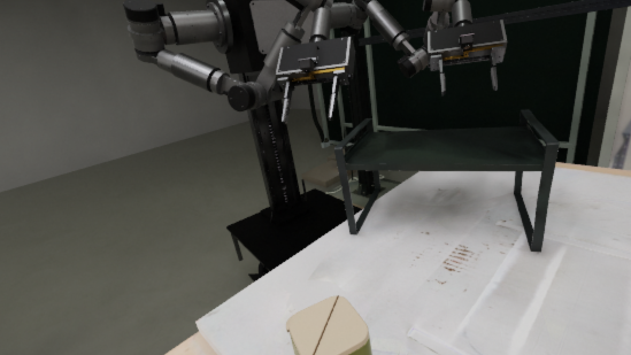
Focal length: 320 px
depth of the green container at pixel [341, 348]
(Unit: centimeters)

~24.5 cm

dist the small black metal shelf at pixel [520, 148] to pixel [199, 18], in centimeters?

~84.1 cm

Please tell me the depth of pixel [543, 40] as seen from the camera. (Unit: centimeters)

~182.3 cm

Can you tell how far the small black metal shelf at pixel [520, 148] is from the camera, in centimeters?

~49.7 cm

